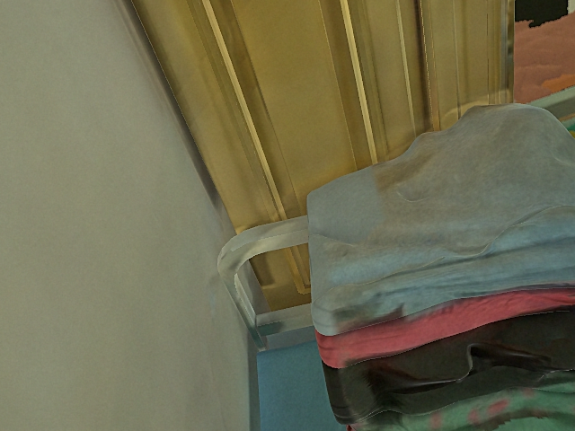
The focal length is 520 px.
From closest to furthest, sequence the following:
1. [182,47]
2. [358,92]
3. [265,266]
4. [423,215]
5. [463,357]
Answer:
[463,357] < [423,215] < [182,47] < [358,92] < [265,266]

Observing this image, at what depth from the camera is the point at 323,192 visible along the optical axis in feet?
2.118

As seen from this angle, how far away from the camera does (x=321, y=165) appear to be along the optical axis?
2.259ft

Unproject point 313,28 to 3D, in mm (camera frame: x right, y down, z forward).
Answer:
(28, -205, 573)

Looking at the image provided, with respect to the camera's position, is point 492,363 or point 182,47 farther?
point 182,47

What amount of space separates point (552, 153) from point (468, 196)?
0.281 ft

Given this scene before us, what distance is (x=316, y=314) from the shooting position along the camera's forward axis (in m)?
0.459

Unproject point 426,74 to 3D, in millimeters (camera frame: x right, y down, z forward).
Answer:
(165, -169, 621)

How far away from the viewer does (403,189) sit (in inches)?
22.46

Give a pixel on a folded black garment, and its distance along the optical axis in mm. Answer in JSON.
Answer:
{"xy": [486, 352], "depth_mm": 462}

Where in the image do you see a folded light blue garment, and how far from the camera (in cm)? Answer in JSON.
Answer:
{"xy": [425, 211], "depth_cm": 50.9}

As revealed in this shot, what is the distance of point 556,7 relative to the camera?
57.1 cm

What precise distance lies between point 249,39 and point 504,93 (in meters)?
0.319

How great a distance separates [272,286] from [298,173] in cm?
22.4

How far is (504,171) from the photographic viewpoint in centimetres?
49.6

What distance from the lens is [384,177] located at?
23.23 inches

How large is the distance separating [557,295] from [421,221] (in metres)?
0.135

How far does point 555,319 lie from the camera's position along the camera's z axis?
43.8 cm

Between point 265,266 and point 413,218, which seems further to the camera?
point 265,266
